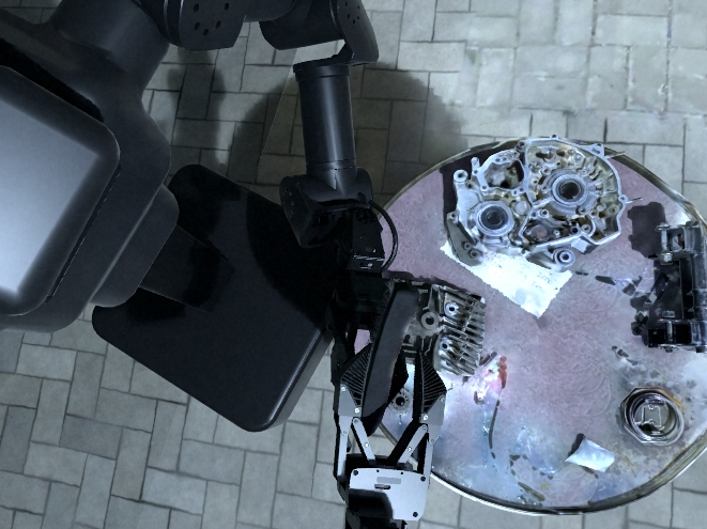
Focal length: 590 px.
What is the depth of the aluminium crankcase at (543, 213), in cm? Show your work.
True span ≈ 19.8 cm
Endpoints: (540, 265), (548, 137)
Span in the image = √((548 - 540)² + (265 - 137)²) = 128 px
Distance = focal length · true span / span in the image = 590 · 19.8 / 128 = 91.3 cm
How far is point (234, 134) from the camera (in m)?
2.054
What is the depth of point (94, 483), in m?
1.922
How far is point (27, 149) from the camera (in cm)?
37.2
